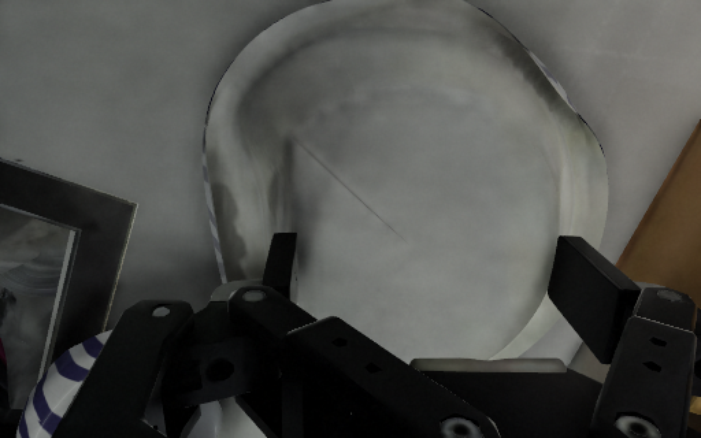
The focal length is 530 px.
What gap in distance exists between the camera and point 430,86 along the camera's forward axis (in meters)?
0.15

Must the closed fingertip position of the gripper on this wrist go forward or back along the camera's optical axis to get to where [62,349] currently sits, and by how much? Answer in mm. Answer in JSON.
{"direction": "forward", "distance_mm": 33}

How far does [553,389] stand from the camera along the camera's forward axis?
3.68 inches

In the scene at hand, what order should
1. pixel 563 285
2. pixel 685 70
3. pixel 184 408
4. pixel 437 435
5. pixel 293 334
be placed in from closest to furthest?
pixel 437 435 < pixel 293 334 < pixel 184 408 < pixel 563 285 < pixel 685 70

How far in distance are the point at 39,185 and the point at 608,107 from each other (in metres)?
0.20

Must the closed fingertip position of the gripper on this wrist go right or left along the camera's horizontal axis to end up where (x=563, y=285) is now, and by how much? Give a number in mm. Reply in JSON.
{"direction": "right", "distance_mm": 41}

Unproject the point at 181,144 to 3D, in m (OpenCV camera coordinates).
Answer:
(-0.059, -0.026, 0.183)

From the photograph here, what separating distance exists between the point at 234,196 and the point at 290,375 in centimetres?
10.3

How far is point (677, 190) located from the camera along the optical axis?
0.608ft

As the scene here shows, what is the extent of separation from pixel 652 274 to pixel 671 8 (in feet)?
0.29

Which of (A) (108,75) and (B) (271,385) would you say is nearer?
(B) (271,385)

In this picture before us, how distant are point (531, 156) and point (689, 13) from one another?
81mm

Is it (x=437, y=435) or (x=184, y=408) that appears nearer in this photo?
(x=437, y=435)

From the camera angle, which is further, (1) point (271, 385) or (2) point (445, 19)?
(2) point (445, 19)

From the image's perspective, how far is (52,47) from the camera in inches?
6.70

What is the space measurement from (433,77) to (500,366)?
0.08m

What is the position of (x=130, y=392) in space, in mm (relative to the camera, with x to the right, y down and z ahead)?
(-36, 28, 86)

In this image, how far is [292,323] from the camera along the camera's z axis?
105mm

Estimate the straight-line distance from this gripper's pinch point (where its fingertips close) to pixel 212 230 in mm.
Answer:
73

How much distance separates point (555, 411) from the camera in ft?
0.29

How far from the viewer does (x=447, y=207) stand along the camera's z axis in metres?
0.15

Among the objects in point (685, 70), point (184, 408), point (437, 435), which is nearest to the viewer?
point (437, 435)

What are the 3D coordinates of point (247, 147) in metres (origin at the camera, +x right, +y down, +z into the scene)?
(-0.035, -0.024, 0.178)

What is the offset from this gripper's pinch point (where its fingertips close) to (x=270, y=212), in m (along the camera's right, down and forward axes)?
(-0.050, -0.012, 0.007)

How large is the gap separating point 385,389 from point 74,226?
153 mm

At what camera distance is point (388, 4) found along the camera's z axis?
16.6 cm

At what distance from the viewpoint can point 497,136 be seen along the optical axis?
0.15 m
